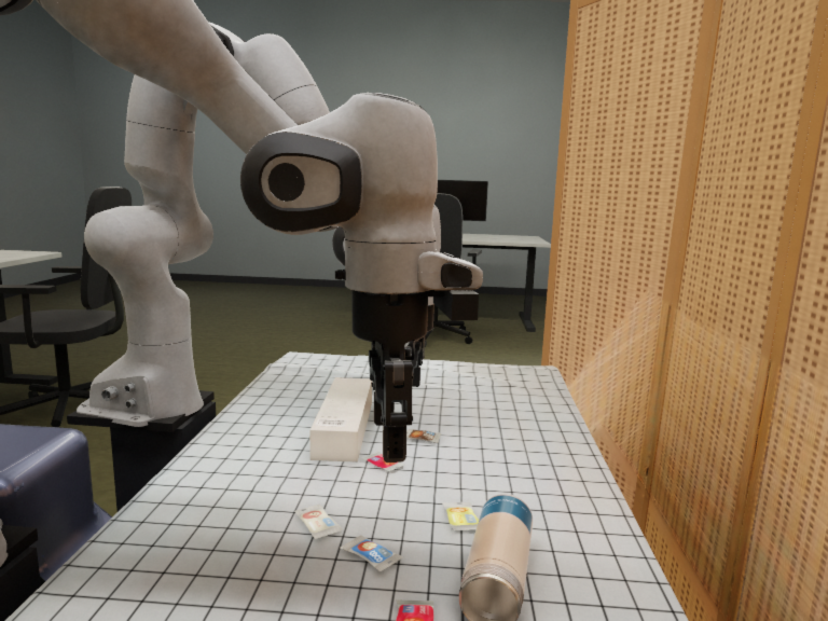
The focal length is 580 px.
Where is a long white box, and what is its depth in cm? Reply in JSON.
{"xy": [336, 424], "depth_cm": 96.9}
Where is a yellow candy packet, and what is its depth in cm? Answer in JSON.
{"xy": [457, 513], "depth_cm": 80.0}
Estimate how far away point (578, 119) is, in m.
1.742
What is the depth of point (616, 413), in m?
1.673
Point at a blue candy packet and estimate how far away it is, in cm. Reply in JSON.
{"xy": [363, 543], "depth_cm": 72.8}
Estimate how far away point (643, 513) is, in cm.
158.8
